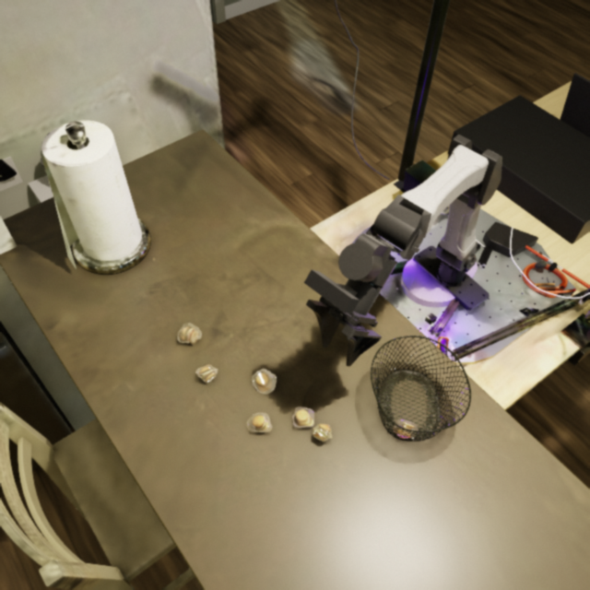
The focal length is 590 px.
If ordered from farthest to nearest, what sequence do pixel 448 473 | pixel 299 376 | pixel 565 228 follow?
pixel 565 228 > pixel 299 376 > pixel 448 473

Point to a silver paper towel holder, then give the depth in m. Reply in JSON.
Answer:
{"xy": [145, 242], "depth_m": 1.380}

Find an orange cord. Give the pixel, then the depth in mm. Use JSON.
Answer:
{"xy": [526, 270], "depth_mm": 1495}

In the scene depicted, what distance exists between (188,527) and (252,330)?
418 mm

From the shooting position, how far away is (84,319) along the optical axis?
127.5 centimetres

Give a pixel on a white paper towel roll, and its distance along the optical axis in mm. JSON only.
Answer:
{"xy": [98, 195], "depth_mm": 1187}

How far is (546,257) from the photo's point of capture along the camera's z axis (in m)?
1.501

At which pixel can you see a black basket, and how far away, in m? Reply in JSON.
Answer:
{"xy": [391, 377], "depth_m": 1.193}

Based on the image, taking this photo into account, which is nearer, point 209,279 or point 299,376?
point 299,376

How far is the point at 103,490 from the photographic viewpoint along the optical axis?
1.348 meters

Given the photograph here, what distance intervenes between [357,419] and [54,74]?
1.511 metres

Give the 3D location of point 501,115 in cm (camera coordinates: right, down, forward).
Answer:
(61.9, -53.9, 176.6)

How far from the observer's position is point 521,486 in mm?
1066

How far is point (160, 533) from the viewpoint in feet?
4.244

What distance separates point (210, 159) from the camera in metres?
1.590

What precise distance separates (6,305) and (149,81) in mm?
1040

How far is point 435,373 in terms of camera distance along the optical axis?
1164 mm

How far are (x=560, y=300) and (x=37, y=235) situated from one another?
1.287 metres

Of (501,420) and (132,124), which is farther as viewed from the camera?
(132,124)

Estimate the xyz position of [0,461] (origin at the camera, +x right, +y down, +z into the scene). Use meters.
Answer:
(-0.585, 0.331, 1.169)

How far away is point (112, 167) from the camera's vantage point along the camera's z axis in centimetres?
117.3
